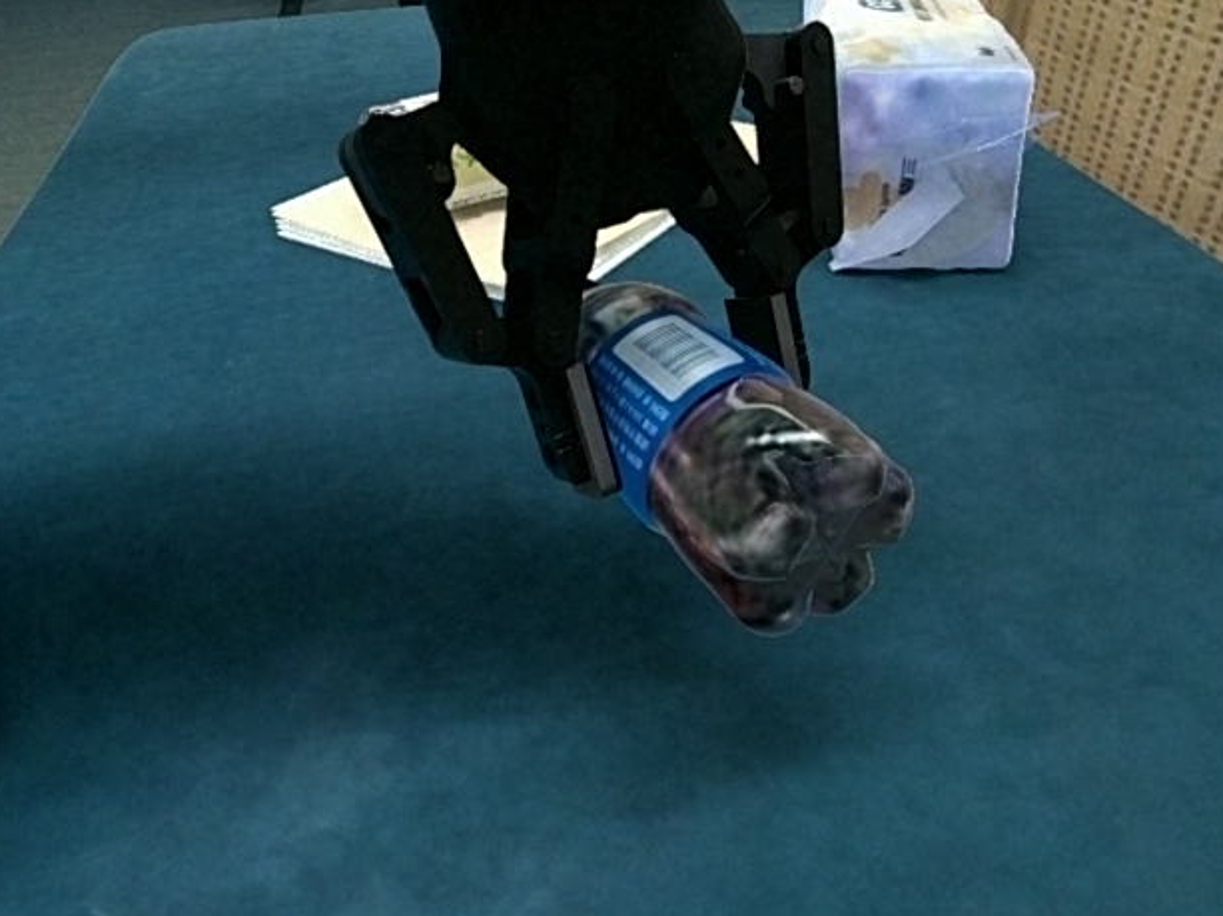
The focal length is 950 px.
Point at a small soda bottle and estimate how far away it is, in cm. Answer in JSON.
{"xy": [735, 426], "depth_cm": 23.3}
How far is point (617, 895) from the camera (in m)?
0.265
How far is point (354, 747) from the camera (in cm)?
30.4
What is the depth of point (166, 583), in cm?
36.2
